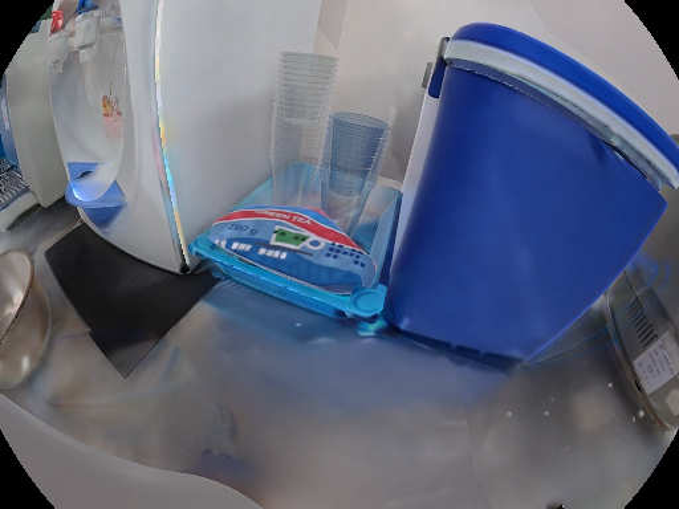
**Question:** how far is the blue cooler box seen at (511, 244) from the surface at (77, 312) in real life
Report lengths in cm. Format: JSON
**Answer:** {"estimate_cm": 42.2}

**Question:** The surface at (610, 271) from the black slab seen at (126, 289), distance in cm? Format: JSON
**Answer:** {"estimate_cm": 46.6}

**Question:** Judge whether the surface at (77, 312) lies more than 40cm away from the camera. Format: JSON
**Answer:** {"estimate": false}

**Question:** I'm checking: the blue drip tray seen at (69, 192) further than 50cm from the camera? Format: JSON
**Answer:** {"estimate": false}

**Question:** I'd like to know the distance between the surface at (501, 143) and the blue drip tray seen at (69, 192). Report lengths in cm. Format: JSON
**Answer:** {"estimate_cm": 44.3}

